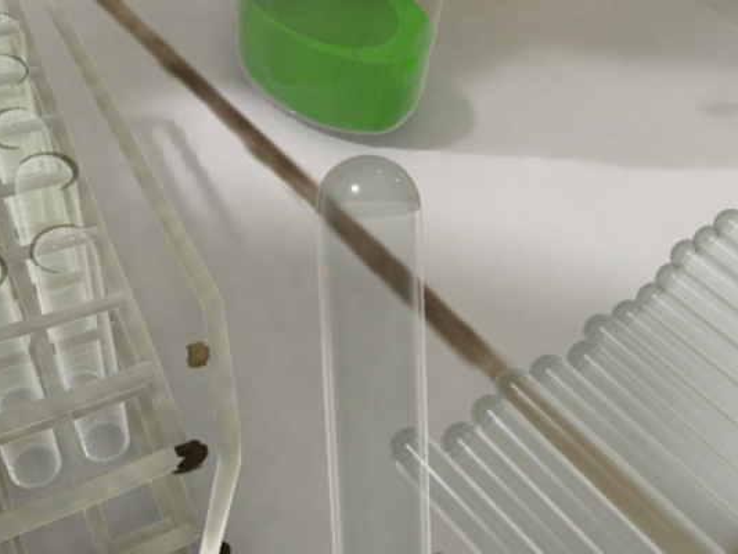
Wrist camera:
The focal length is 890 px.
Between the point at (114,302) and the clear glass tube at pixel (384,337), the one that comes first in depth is the clear glass tube at pixel (384,337).
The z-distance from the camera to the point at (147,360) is 15.7 cm.
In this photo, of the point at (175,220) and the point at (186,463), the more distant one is the point at (175,220).
